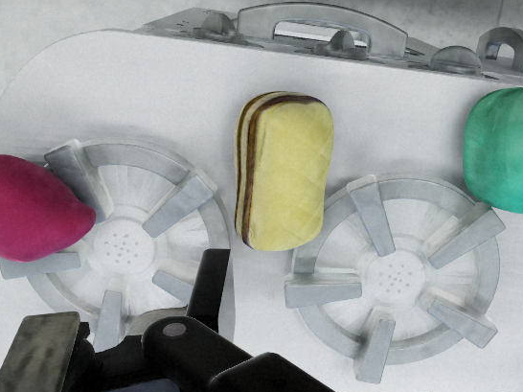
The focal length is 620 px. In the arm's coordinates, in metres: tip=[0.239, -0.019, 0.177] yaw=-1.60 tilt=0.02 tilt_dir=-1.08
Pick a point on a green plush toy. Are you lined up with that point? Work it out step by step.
Green plush toy: pixel (511, 140)
Going straight down, the gripper lands at: (332, 123)
Offset right in the picture ≈ 0.089 m
Offset up in the picture ≈ -0.005 m
Picture right, in the arm's axes = (cos(yaw), sin(yaw)) = (cos(-1.60), sin(-1.60)) = (-0.029, -1.000)
Picture up, in the arm's axes = (-sin(yaw), cos(yaw)) = (1.000, -0.029)
Move = offset right × picture right + offset up × picture up = 0.089 × (-0.029, -1.000) + (-0.005) × (1.000, -0.029) = (-0.008, -0.089) m
Goal = tip + move = (0.239, -0.019) + (-0.008, -0.089) = (0.231, -0.108) m
Distance to move = √((-0.008)² + (-0.089)²) = 0.089 m
Lined up (within 0.02 m)? 0.089 ≥ 0.02, so no
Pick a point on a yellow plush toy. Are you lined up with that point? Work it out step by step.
Yellow plush toy: pixel (273, 160)
Going straight down, the gripper lands at: (332, 123)
Offset right in the picture ≈ -0.032 m
Offset up in the picture ≈ -0.015 m
Picture right, in the arm's axes = (cos(yaw), sin(yaw)) = (cos(-1.60), sin(-1.60)) = (-0.029, -1.000)
Picture up, in the arm's axes = (-sin(yaw), cos(yaw)) = (1.000, -0.029)
Move = offset right × picture right + offset up × picture up = -0.032 × (-0.029, -1.000) + (-0.015) × (1.000, -0.029) = (-0.014, 0.032) m
Goal = tip + move = (0.239, -0.019) + (-0.014, 0.032) = (0.225, 0.013) m
Distance to move = √((-0.014)² + 0.032²) = 0.035 m
Lined up (within 0.02 m)? 0.035 ≥ 0.02, so no
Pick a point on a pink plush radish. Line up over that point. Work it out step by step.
Pink plush radish: pixel (25, 222)
Going straight down, the gripper lands at: (332, 123)
Offset right in the picture ≈ -0.159 m
Offset up in the picture ≈ -0.044 m
Picture right, in the arm's axes = (cos(yaw), sin(yaw)) = (cos(-1.60), sin(-1.60)) = (-0.029, -1.000)
Picture up, in the arm's axes = (-sin(yaw), cos(yaw)) = (1.000, -0.029)
Move = offset right × picture right + offset up × picture up = -0.159 × (-0.029, -1.000) + (-0.044) × (1.000, -0.029) = (-0.039, 0.160) m
Goal = tip + move = (0.239, -0.019) + (-0.039, 0.160) = (0.200, 0.141) m
Distance to move = √((-0.039)² + 0.160²) = 0.165 m
Lined up before moving (within 0.02 m)? 0.165 ≥ 0.02, so no
